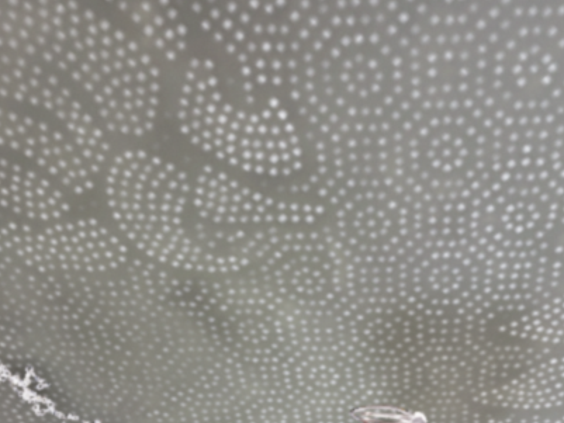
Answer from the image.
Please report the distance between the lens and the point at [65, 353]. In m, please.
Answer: 0.173 m
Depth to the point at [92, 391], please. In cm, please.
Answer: 18.0 cm
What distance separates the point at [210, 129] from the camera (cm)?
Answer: 13.1 cm
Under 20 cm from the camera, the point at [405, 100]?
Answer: yes
